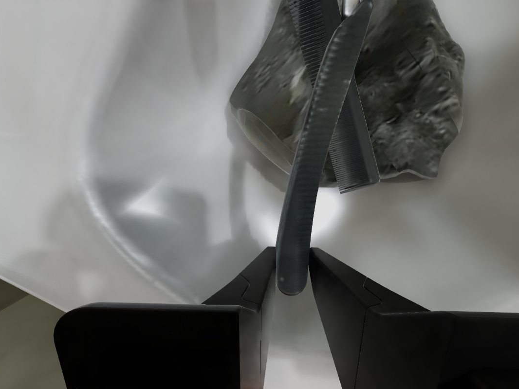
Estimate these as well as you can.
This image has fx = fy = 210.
The gripper tips — how far from the long black comb located at <361, 173>?
Approx. 3.8 inches

